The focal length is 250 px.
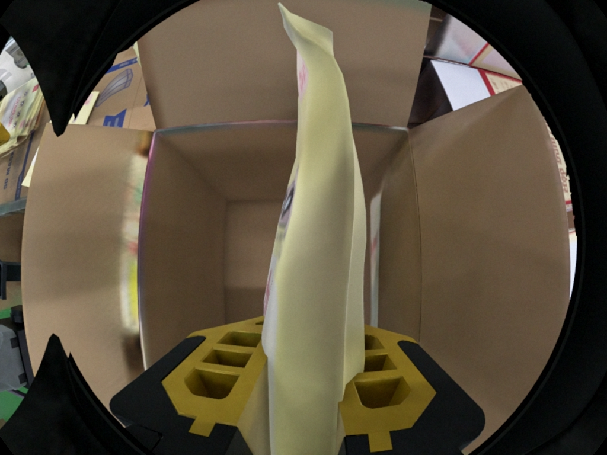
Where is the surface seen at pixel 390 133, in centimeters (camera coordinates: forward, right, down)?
(15.5, 5.8, -6.3)

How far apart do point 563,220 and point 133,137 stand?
0.787 ft

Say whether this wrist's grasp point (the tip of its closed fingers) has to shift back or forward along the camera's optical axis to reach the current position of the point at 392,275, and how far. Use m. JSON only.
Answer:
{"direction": "forward", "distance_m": 0.087}

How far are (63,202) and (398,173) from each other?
22.4 cm

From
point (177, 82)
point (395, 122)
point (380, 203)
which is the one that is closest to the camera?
point (177, 82)

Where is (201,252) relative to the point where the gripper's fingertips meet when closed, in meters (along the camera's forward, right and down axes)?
(0.150, -0.103, -0.012)

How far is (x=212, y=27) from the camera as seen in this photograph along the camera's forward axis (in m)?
0.10

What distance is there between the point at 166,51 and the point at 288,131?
3.69 inches

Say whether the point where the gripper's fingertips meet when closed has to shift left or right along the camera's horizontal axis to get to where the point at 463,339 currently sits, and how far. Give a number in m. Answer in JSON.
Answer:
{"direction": "right", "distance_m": 0.084}

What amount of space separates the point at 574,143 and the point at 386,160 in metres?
0.20

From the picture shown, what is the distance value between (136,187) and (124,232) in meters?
0.03

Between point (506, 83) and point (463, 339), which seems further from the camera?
point (506, 83)

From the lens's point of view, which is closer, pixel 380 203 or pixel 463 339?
pixel 463 339

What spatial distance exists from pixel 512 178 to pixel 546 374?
0.12m

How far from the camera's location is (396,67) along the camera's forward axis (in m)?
0.12

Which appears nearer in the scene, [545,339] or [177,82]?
[545,339]

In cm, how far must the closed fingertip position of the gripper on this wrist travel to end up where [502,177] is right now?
11.6

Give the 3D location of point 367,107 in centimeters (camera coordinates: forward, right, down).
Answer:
(13.9, 3.9, -7.3)

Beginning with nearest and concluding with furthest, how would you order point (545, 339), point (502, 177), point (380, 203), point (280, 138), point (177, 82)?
1. point (545, 339)
2. point (502, 177)
3. point (177, 82)
4. point (280, 138)
5. point (380, 203)

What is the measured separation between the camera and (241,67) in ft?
0.39

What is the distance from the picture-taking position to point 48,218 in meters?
0.10

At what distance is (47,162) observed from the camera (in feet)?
0.32

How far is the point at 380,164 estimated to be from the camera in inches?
8.10

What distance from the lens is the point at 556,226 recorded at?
7.2 cm

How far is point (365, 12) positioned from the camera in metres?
0.10

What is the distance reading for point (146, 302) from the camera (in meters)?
0.14

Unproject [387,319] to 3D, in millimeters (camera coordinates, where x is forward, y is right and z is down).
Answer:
(183, 66, 72)
